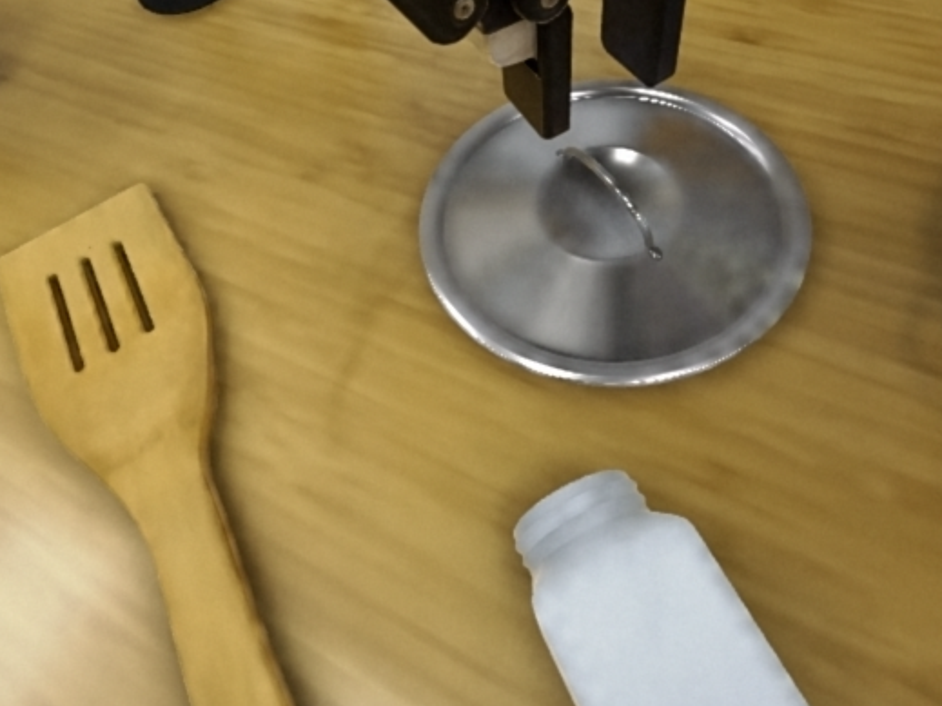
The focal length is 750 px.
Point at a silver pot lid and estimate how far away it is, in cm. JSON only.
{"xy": [661, 293], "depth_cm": 21.6}
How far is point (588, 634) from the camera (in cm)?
14.0
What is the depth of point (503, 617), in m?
0.179
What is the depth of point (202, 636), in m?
0.177
